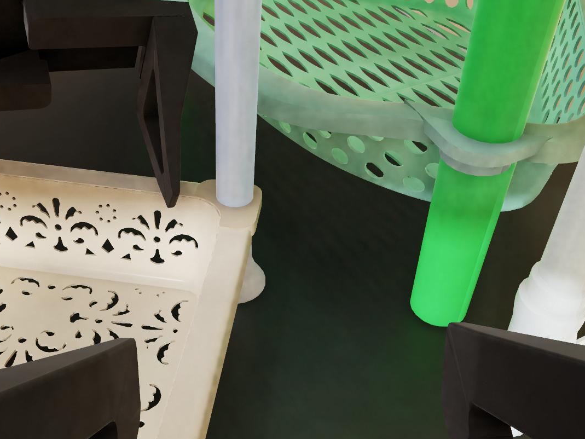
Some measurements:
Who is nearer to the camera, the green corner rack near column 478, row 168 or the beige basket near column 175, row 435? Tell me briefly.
The beige basket is closer to the camera.
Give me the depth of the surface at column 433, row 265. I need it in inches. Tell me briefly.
12.7 inches from the camera.
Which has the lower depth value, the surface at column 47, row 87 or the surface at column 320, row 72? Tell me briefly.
It's the surface at column 47, row 87.
